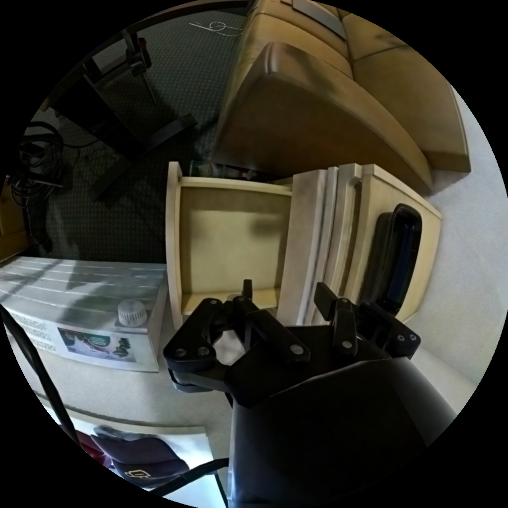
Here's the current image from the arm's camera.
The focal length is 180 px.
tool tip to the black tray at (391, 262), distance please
25.9 cm

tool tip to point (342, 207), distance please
17.7 cm

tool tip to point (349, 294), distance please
16.5 cm

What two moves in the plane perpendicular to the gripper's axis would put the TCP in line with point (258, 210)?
left by 1.1 cm, up by 7.1 cm

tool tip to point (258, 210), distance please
37.9 cm

